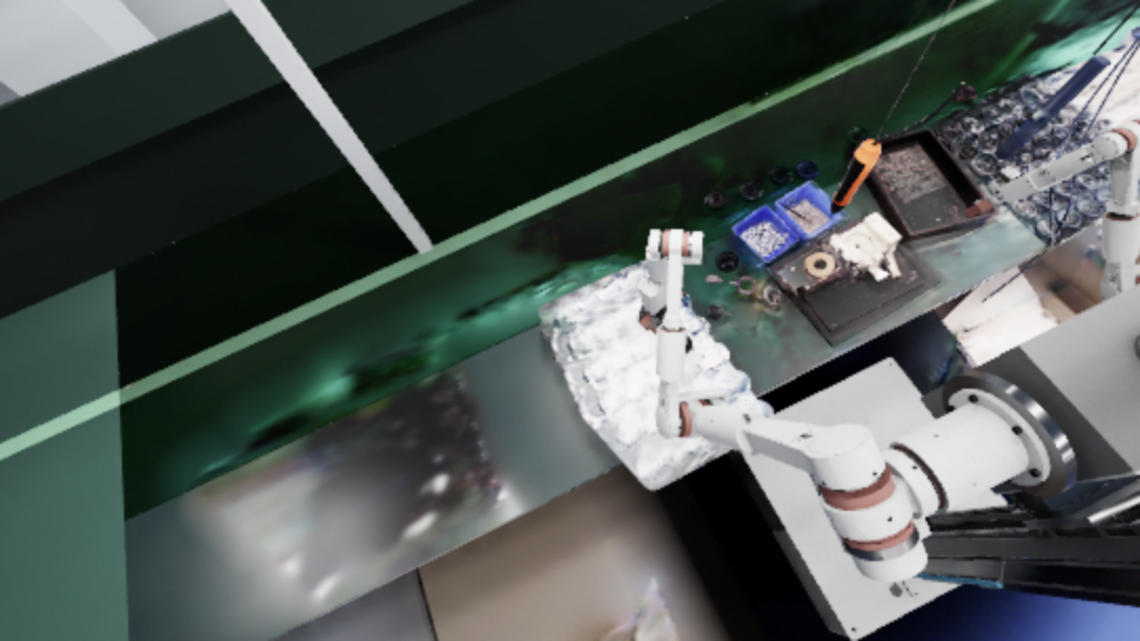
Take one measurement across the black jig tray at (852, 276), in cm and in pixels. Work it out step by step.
Physical size ≈ 33.5 cm
Edges: (798, 308), (902, 245)
Apparent size = √((902 - 798)² + (308 - 245)²) = 122 px
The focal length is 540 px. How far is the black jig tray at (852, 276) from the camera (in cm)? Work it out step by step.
Distance from the camera = focal length × physical size / apparent size = 540 × 33.5 / 122 = 148.3 cm
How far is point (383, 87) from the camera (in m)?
2.01
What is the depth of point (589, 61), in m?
1.92
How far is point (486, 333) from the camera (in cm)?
151.2
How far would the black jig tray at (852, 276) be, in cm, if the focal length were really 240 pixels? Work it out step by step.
Distance from the camera = focal length × physical size / apparent size = 240 × 33.5 / 122 = 65.9 cm
